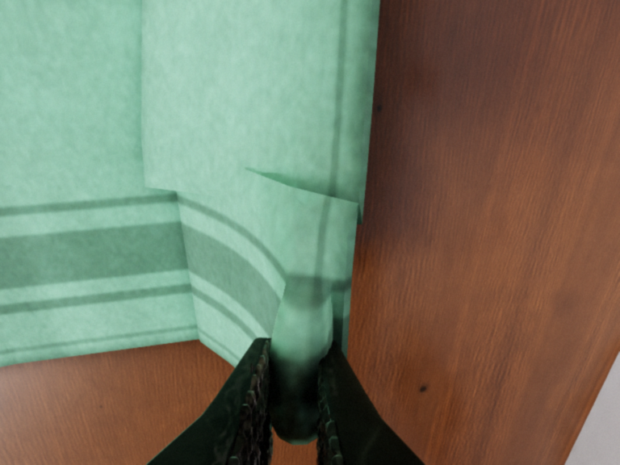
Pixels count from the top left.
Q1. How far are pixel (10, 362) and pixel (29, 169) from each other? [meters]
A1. approx 0.081 meters

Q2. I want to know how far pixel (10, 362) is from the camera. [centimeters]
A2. Estimated at 15.3 centimeters.

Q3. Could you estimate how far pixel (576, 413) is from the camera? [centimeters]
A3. Estimated at 30.3 centimeters.

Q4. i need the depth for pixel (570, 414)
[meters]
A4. It's roughly 0.301 meters from the lens.

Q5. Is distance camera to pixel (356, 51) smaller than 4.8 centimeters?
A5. no

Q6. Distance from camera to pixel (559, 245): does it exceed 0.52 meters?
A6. no

